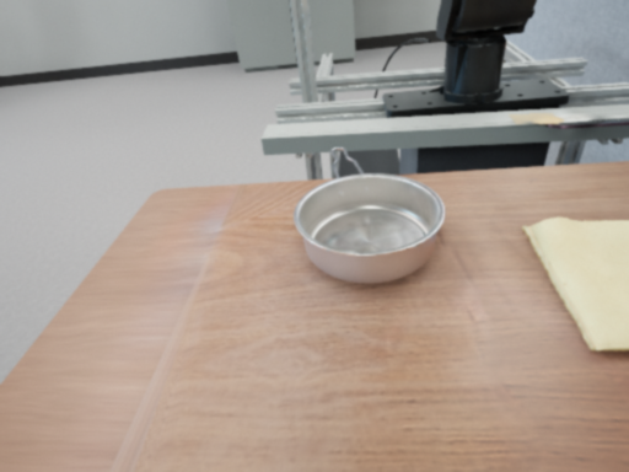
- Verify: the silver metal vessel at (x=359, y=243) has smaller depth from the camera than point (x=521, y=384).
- No
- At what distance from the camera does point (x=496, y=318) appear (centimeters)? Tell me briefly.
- About 21.1cm.
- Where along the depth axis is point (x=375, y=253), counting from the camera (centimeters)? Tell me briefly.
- 22.0cm from the camera.
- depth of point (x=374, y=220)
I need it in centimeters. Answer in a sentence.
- It's 29.7cm away.
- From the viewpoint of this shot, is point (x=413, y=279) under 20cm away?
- No
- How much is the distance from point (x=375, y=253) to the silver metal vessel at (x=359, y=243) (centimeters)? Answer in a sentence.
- That's roughly 5.6cm.
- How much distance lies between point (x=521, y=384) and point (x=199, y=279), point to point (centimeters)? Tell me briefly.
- ~19.6cm
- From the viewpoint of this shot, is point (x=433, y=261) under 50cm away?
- Yes
